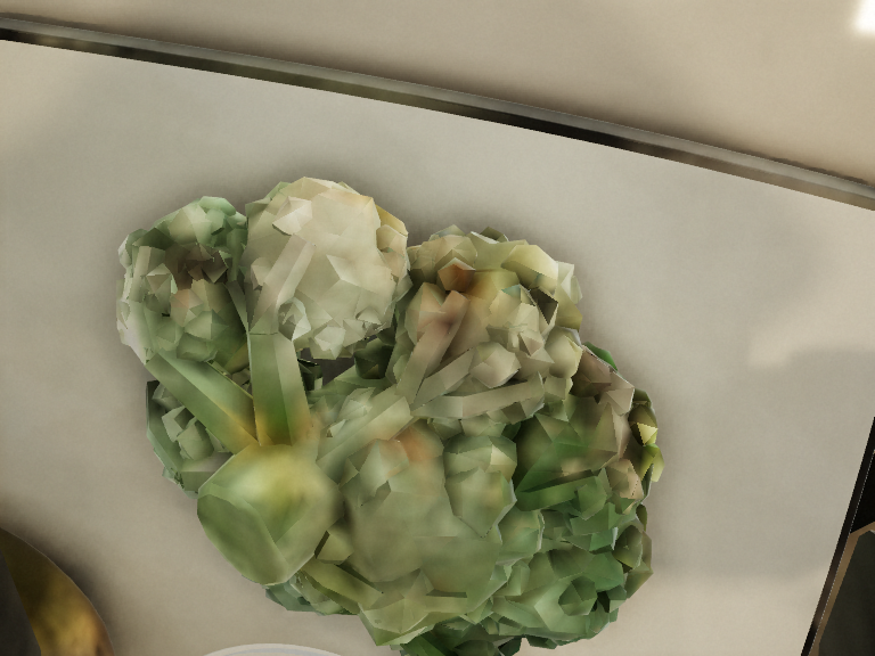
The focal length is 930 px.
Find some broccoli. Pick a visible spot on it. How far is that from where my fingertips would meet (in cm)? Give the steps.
Where the fingertips would meet: pixel (427, 531), depth ~ 9.3 cm
Broccoli: pixel (449, 469), depth ~ 9.1 cm
Ahead = object depth - fingertip depth = 9.1 - 9.3 = -0.2 cm
Right of the fingertips ~ 0.2 cm
Down from the fingertips ~ -0.7 cm
Straight-line distance = sqrt(ahead**2 + right**2 + down**2) = sqrt((-0.2)**2 + 0.2**2 + (-0.7)**2) = 0.8 cm
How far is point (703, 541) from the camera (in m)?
0.126
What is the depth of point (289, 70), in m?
0.110
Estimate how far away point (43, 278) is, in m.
0.123
